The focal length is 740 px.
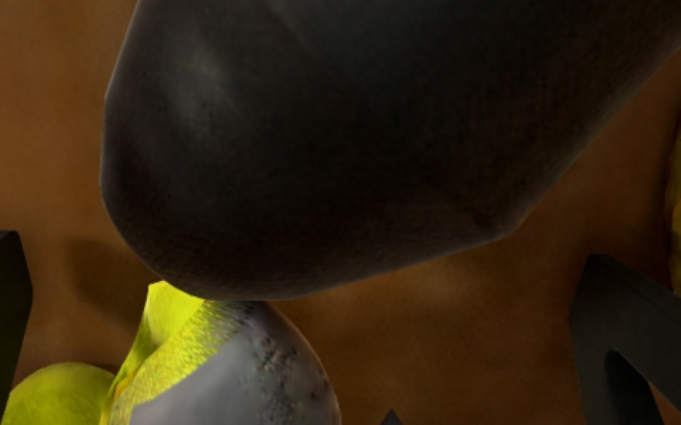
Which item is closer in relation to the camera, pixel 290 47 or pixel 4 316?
pixel 290 47

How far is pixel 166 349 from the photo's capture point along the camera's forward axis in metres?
0.078

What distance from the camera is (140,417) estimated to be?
7.6 centimetres

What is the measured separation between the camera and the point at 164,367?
7.7 cm

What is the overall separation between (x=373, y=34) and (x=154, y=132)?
0.022 meters

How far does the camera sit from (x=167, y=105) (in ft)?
0.203

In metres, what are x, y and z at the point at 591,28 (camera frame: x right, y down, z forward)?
(0.019, -0.014, 0.056)

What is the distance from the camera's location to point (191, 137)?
61 millimetres

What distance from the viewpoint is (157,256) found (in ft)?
0.233

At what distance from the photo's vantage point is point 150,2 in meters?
0.064

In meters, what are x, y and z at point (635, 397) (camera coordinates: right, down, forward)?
(0.041, 0.026, 0.106)

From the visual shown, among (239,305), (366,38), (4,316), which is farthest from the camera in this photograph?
(4,316)

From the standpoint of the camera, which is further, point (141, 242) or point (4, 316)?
point (4, 316)

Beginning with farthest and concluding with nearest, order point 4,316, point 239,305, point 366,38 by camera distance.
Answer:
point 4,316
point 239,305
point 366,38

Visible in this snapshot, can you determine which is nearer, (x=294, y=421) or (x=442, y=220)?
(x=442, y=220)

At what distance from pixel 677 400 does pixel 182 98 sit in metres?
0.067

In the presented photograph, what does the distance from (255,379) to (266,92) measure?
35 mm

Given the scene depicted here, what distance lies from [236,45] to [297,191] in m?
0.012

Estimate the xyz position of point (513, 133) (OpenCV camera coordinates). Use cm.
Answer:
(1.3, -0.6, 5.8)

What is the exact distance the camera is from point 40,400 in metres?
0.131

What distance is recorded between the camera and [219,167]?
6.1 cm

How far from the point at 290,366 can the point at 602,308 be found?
0.051 m
